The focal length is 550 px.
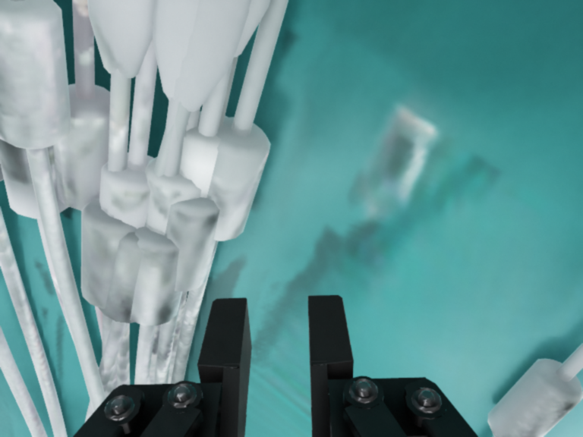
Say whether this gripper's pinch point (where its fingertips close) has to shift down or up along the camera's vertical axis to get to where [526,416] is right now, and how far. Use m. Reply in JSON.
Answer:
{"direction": "down", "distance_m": 0.041}

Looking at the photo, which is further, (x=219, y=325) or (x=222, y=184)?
(x=222, y=184)

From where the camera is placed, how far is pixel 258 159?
0.441 ft

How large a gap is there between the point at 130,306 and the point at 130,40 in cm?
7.4

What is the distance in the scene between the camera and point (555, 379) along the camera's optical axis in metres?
0.17

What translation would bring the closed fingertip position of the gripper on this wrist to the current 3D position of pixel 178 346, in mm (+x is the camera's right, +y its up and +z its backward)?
(-36, -22, -66)

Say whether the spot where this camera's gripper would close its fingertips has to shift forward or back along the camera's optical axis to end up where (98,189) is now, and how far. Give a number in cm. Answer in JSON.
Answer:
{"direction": "forward", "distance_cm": 2.3}

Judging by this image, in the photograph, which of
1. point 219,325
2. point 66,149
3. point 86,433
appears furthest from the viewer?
point 66,149

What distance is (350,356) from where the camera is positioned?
102 mm

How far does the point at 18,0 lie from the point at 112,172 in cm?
4.4

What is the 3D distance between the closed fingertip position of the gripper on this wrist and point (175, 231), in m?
0.04

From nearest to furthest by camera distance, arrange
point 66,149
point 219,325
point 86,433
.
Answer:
point 86,433, point 219,325, point 66,149

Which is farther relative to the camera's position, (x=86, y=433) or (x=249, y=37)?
(x=249, y=37)

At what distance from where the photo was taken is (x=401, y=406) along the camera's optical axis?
93 mm

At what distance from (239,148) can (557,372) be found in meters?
0.12

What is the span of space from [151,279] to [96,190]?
2.8 centimetres

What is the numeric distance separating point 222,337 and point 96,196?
6.2 centimetres

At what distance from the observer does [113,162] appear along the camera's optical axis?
13.6 cm

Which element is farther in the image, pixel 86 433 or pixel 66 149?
pixel 66 149

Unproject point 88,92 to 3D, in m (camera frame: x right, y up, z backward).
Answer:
(-0.049, 0.031, -0.133)

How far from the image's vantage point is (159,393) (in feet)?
0.32

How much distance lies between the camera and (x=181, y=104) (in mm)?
125

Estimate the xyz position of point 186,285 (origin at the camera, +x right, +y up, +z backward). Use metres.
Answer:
(-0.029, -0.019, -0.153)

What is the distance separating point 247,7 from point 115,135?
0.04 metres

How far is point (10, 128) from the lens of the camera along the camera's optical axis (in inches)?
4.72

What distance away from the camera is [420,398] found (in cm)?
8.8

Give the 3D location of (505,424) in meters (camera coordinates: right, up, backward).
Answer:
(0.071, -0.068, -0.181)
